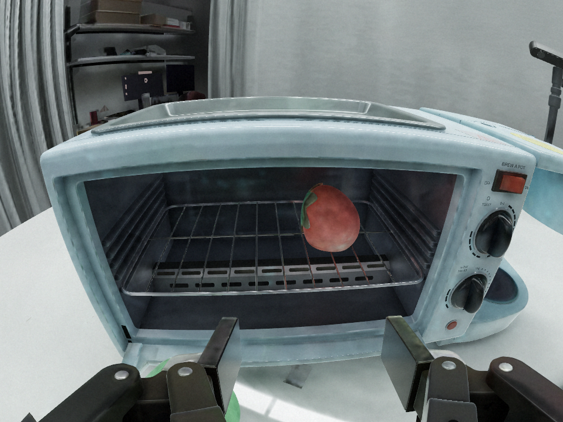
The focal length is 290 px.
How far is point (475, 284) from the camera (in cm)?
19.0
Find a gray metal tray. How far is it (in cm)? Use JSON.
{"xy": [215, 107], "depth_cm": 25.5}
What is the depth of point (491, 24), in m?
0.587
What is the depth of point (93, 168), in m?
0.124
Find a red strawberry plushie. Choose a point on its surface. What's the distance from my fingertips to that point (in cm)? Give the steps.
Where the fingertips would meet: at (312, 334), depth ≈ 12.4 cm
Red strawberry plushie: at (326, 225), depth ≈ 22.5 cm
Forward = object depth − fingertip depth = 22.5 − 12.4 = 10.1 cm
Right of the fingertips ≈ 1.6 cm
Down from the fingertips ≈ -5.3 cm
Straight-line distance = √(forward² + right² + down²) = √(10.1² + 1.6² + (-5.3)²) = 11.5 cm
